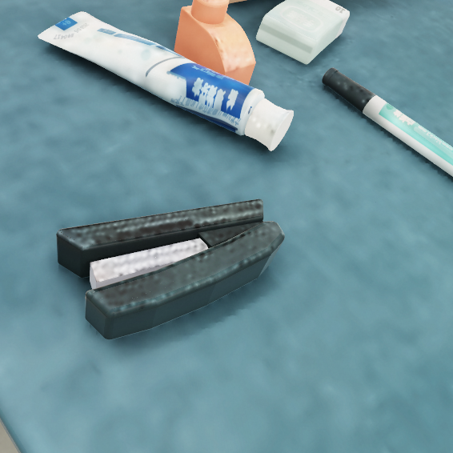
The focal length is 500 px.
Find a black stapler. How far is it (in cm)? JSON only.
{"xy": [127, 294], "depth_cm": 23.9}
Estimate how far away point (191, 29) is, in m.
0.38
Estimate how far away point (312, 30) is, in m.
0.42
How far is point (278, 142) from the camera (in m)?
0.35
